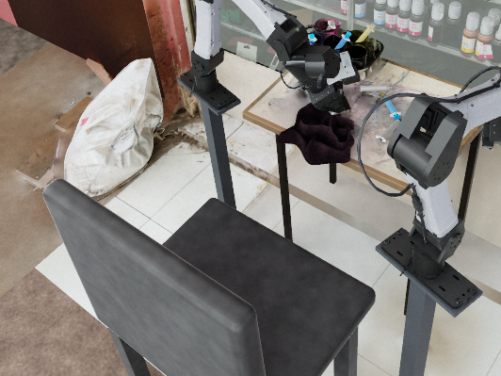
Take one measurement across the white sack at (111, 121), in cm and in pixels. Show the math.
Physical span ≈ 30.2 cm
Opposite edges: (87, 105), (152, 148)
Span in the image = √((152 - 87)² + (148 - 105)²) = 78 px
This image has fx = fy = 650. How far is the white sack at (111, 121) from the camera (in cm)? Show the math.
Distance from the camera = focal length × physical span / span in the image = 650 × 30.2 / 78 = 251.7 cm
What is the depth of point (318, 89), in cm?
157.7
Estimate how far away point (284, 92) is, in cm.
183.1
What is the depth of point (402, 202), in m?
2.263
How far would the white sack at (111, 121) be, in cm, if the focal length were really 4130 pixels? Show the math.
Distance from the camera = focal length × physical span / span in the image = 4130 × 30.2 / 78 = 1599.1 cm
